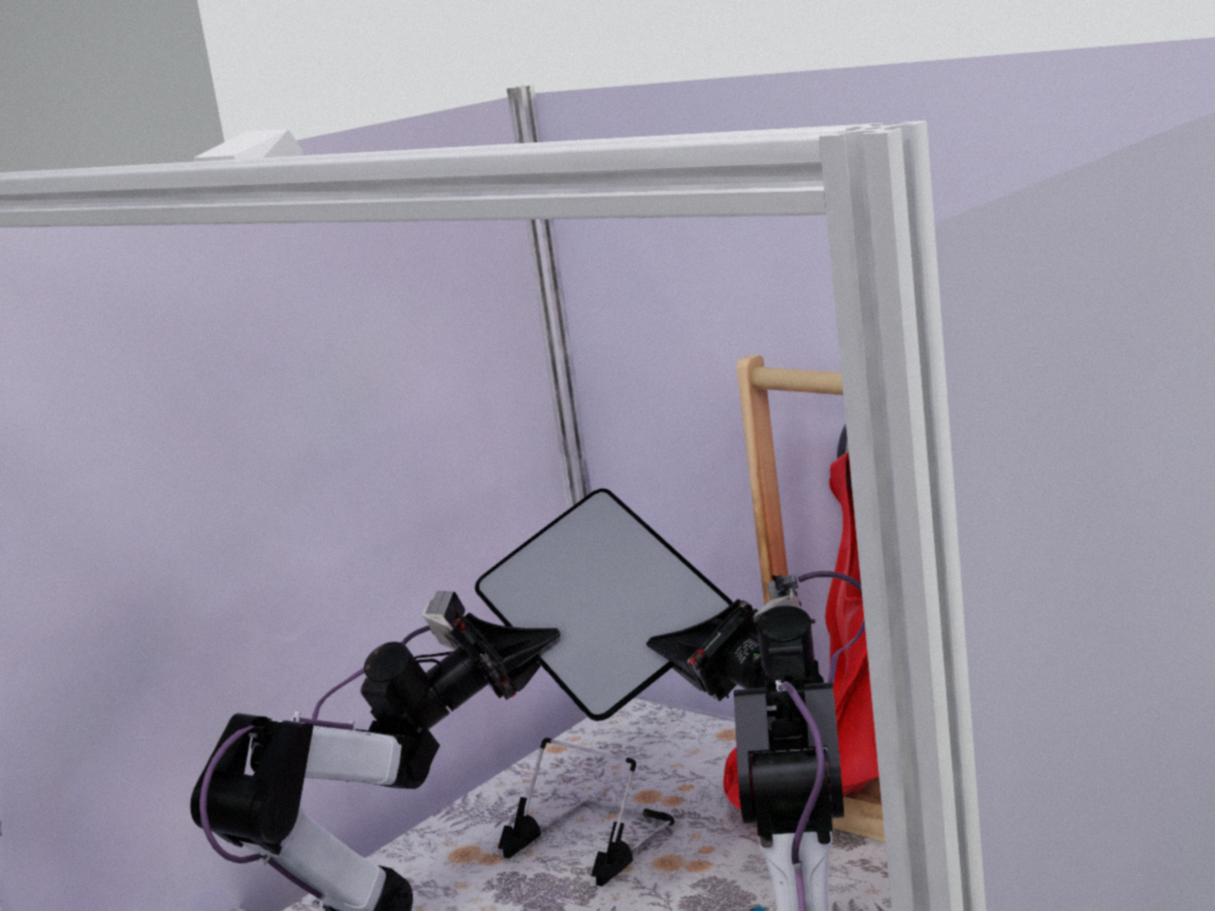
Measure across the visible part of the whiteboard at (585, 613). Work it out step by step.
True size ≈ 21.4 cm
Edge pixels: (535, 658), (666, 541)
Size in the image = √((666 - 535)² + (658 - 541)²) = 176 px
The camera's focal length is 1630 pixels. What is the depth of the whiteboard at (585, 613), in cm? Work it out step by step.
Depth = focal length × true size / size in the image = 1630 × 21.4 / 176 = 198.2 cm
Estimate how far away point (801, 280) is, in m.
2.169
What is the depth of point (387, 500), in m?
2.246
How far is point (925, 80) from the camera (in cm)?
196.8
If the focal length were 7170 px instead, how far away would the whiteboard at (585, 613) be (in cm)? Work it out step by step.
Depth = focal length × true size / size in the image = 7170 × 21.4 / 176 = 871.8 cm
